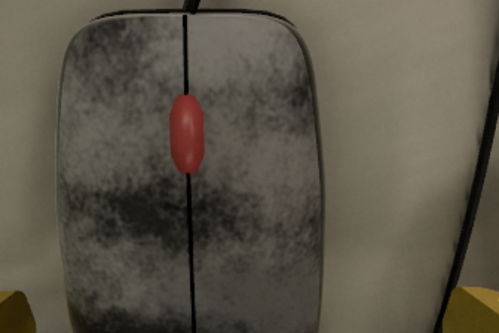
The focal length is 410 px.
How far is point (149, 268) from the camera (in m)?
0.076
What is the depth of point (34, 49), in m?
0.091
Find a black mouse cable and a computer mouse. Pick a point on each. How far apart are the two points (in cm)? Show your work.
Black mouse cable: at (468, 226), depth ≈ 11.2 cm
Computer mouse: at (175, 321), depth ≈ 8.0 cm
Gap in the image plane ≈ 7.8 cm
Depth gap = 11.2 − 8.0 = 3.2 cm
Straight-line distance = √(gap in the image plane² + depth gap²) = √(7.8² + 3.2²) = 8.4 cm
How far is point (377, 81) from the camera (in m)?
0.097
